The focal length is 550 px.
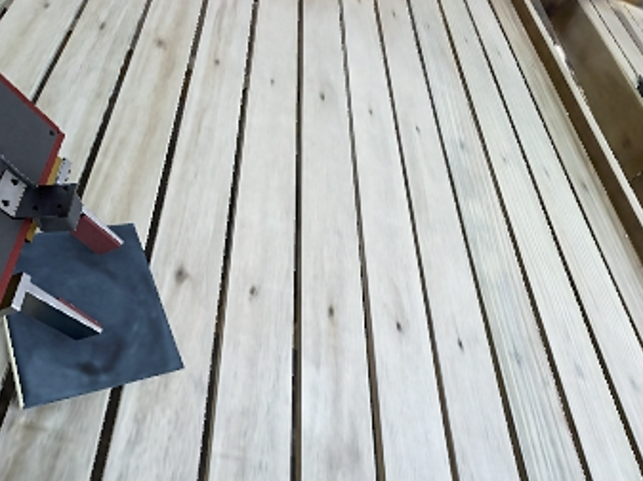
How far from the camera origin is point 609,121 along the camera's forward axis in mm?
1267

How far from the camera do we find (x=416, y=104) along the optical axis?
31.47 inches

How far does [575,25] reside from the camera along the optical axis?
1474mm

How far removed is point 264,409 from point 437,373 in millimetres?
184

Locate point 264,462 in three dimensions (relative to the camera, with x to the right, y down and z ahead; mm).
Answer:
(-43, 160, 392)

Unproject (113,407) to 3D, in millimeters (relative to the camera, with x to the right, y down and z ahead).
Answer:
(-291, 233, 727)

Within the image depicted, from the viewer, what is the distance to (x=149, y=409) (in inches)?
14.78

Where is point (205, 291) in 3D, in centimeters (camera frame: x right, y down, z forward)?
(-10.1, 4.3, 45.5)

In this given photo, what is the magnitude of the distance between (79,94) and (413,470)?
46.4 cm

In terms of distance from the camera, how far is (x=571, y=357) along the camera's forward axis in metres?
0.609

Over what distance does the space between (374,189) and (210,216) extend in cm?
21.2

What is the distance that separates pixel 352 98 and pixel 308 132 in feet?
0.388

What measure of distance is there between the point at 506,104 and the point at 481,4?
1.142 ft

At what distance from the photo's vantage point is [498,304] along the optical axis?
0.612 m

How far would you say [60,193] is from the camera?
324 millimetres

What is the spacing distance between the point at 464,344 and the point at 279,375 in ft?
0.672

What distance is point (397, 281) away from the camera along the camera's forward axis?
0.563m

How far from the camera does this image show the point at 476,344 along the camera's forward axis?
56.1cm
